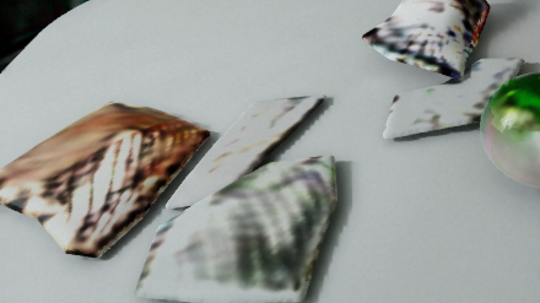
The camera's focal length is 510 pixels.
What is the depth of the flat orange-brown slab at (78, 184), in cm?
46.8
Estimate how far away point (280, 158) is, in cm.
38.8
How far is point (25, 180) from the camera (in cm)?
46.3
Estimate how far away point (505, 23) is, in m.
0.43
